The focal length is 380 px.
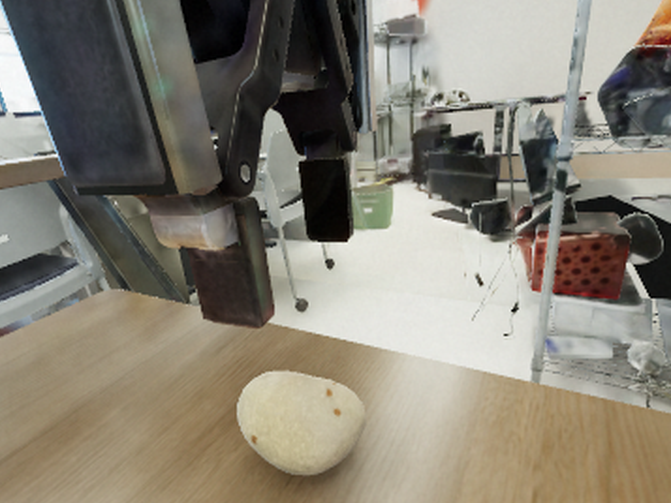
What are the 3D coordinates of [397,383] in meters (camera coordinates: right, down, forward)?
(0.033, 0.072, 0.207)

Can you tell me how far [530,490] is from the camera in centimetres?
14.7

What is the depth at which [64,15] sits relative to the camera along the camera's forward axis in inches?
2.38

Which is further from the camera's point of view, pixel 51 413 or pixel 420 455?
pixel 51 413

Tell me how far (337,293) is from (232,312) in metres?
1.83

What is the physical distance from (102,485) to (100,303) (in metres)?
0.21

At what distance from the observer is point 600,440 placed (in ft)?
0.55

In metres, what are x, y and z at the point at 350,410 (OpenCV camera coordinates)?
(0.006, 0.065, 0.155)

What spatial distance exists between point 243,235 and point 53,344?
0.27m

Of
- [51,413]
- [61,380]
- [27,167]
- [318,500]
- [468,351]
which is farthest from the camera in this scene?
[468,351]

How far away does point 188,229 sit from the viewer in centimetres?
8.7

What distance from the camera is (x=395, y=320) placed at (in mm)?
1644

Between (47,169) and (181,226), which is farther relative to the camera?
(47,169)

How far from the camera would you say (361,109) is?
0.17 m

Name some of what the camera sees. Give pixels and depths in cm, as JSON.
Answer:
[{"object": "potato toy", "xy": [324, 428], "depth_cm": 14.5}]

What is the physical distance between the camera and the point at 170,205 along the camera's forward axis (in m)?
0.09

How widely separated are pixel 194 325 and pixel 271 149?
4.545 ft

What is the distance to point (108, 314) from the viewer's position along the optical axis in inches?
12.24
